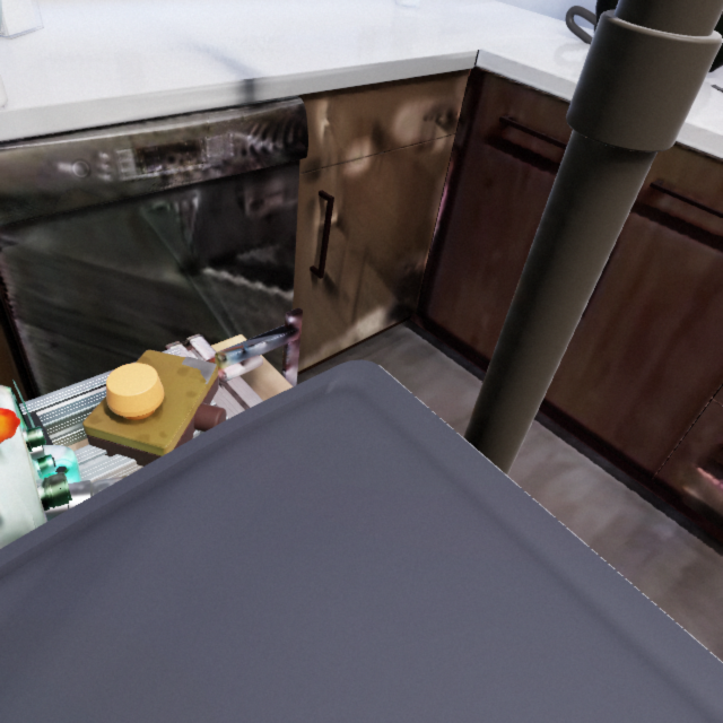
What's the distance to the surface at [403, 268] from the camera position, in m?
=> roughly 1.65 m
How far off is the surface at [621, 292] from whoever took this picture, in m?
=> roughly 1.30 m
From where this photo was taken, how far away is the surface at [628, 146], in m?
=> roughly 0.22 m
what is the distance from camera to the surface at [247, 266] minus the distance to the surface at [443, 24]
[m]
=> roughly -0.29 m
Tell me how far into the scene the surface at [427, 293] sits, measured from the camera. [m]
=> roughly 1.76 m
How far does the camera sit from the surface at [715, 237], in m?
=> roughly 1.12 m
